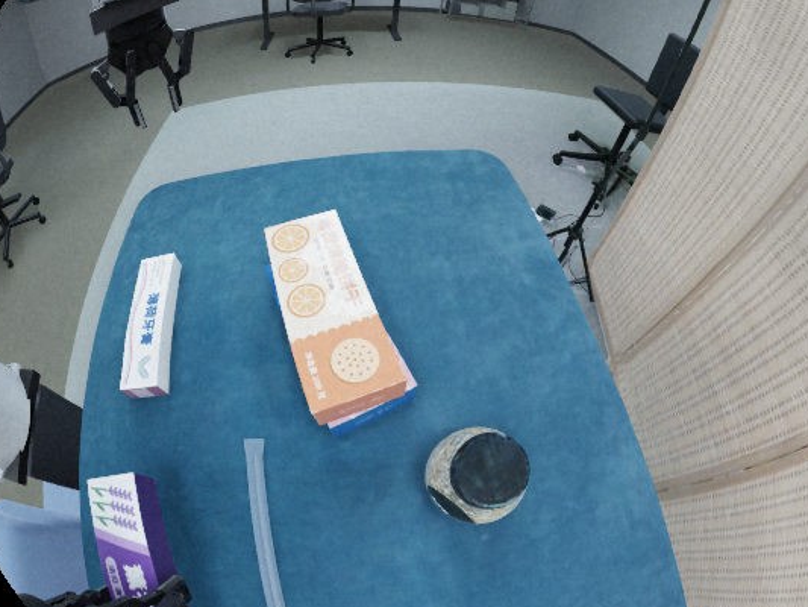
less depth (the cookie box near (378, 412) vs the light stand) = The cookie box.
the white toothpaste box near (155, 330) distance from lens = 34.1 cm.
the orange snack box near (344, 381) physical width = 8.7 cm.
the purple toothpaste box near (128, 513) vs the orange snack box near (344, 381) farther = The orange snack box.
